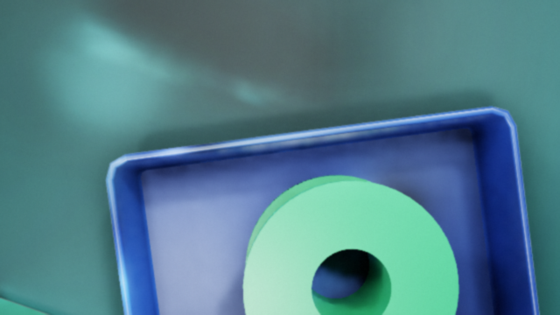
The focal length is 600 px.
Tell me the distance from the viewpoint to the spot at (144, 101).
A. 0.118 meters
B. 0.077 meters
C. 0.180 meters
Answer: C
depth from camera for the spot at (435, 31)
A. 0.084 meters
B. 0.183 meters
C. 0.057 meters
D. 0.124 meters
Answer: B
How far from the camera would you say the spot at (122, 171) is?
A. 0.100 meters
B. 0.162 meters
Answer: B
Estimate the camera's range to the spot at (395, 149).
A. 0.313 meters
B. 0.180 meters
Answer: B
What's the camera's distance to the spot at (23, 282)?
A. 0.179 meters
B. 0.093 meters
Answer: A
